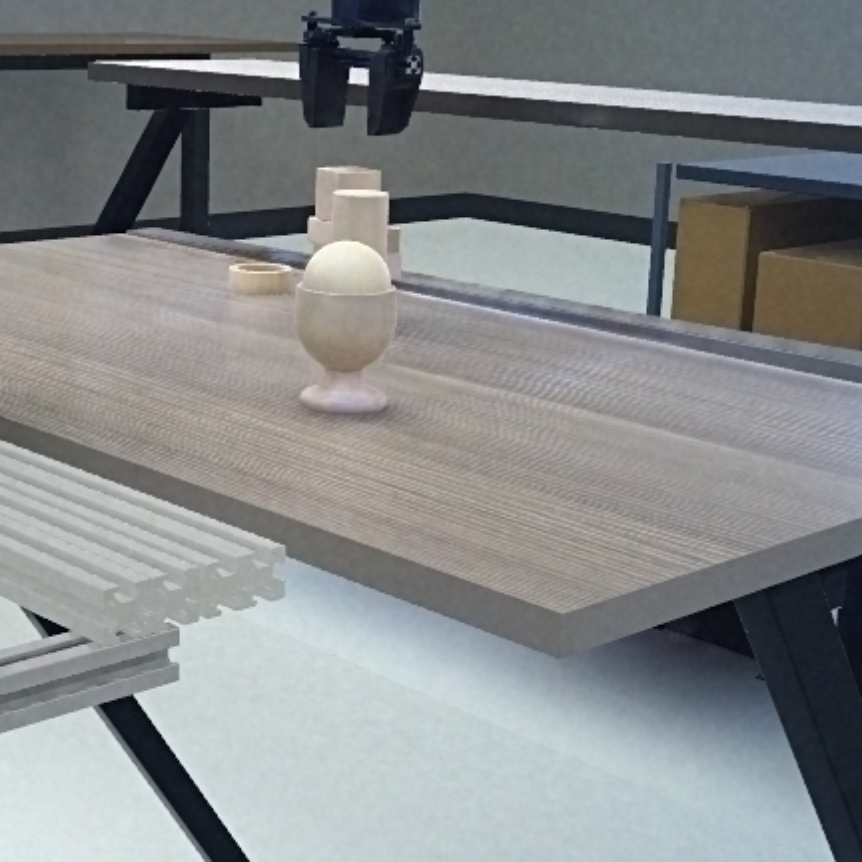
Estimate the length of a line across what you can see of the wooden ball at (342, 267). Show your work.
Physical size ~ 3.8 cm
Edges: (305, 267), (386, 267)
Size in the image = 386 - 305 = 81 px
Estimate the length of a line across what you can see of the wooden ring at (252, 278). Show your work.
Physical size ~ 4.0 cm
Edges: (229, 279), (290, 279)
Size in the image = 290 - 229 = 61 px
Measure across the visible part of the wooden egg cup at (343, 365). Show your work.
Physical size ~ 5.8 cm
Edges: (341, 414), (346, 293)
Size in the image = sqrt((346 - 341)**2 + (414 - 293)**2) = 121 px
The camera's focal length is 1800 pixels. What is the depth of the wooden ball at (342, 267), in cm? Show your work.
Distance from the camera = focal length * physical size / size in the image = 1800 * 3.8 / 81 = 84.4 cm
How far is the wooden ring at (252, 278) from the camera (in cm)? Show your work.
Distance from the camera = focal length * physical size / size in the image = 1800 * 4.0 / 61 = 118.0 cm
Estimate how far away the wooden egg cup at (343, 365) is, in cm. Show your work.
Distance from the camera = focal length * physical size / size in the image = 1800 * 5.8 / 121 = 86.3 cm
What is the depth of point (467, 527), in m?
0.685
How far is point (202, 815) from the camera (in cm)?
159.4
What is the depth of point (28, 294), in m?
1.154
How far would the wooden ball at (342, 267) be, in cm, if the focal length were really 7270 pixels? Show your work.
Distance from the camera = focal length * physical size / size in the image = 7270 * 3.8 / 81 = 341.1 cm
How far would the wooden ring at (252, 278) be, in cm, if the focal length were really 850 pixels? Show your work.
Distance from the camera = focal length * physical size / size in the image = 850 * 4.0 / 61 = 55.7 cm
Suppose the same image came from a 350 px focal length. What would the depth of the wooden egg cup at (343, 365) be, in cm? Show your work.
Distance from the camera = focal length * physical size / size in the image = 350 * 5.8 / 121 = 16.8 cm
